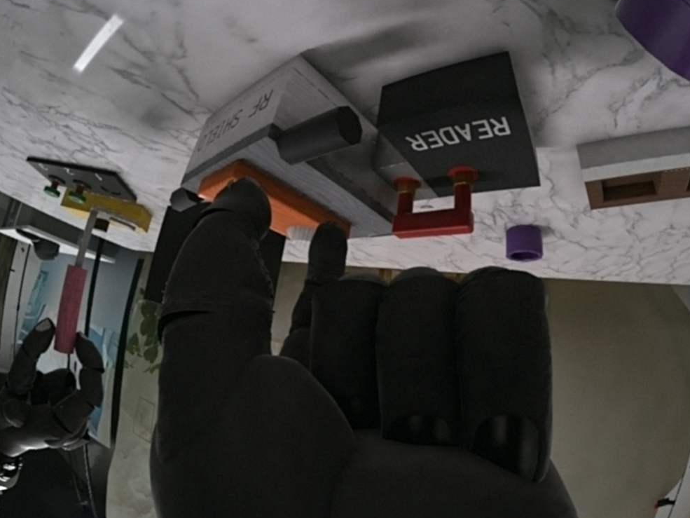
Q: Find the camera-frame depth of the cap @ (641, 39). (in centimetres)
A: 5.3 centimetres
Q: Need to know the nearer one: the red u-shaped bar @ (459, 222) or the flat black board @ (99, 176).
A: The red u-shaped bar
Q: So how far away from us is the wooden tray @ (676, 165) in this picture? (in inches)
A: 4.4 inches
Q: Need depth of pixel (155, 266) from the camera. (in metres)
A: 0.393 metres
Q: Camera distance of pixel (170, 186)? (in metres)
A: 0.350 metres
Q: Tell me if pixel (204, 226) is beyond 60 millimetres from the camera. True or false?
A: True
